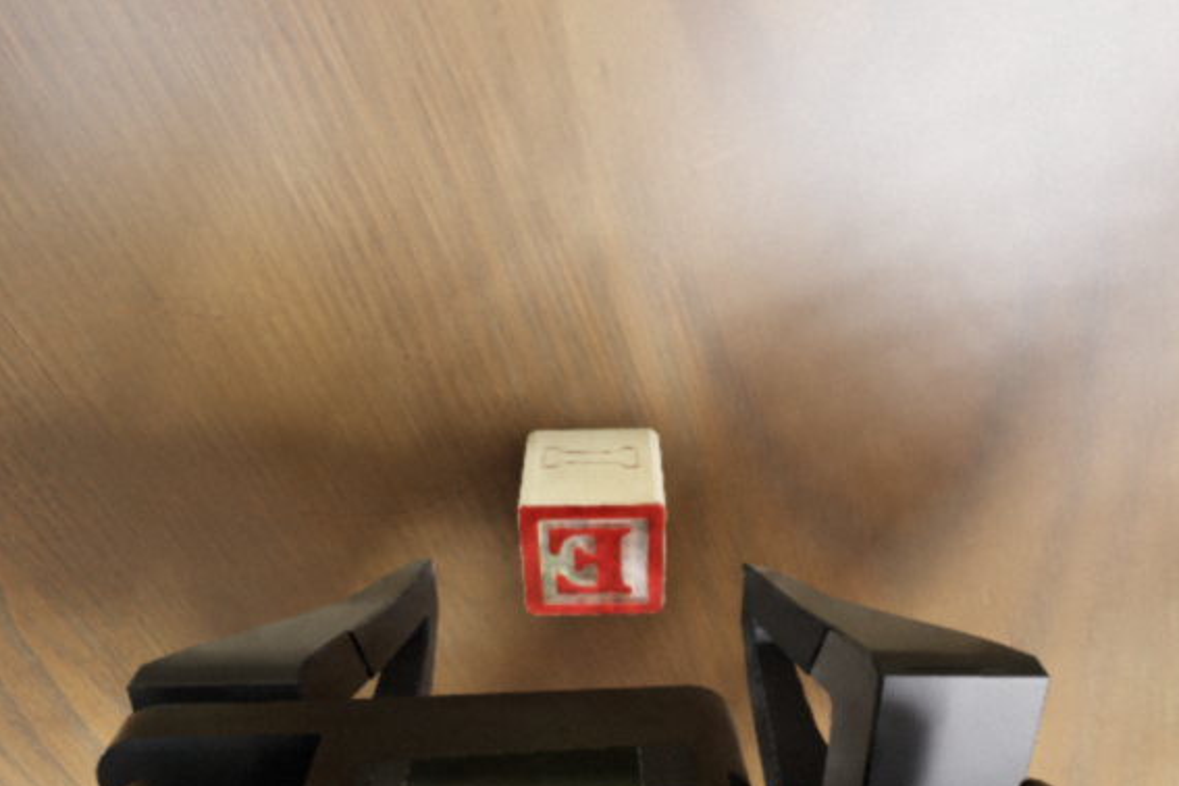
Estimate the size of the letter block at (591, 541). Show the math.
True span ≈ 4.1 cm
Edge pixels: (591, 430), (591, 612)
Apparent span = 612 − 430 = 182 px
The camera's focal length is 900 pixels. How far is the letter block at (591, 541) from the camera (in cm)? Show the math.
Depth = focal length × true span / apparent span = 900 × 4.1 / 182 = 20.3 cm
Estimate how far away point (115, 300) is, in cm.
19.0
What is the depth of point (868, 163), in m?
0.17
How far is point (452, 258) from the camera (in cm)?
18.4
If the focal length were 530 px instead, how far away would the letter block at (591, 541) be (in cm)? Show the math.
Depth = focal length × true span / apparent span = 530 × 4.1 / 182 = 11.9 cm
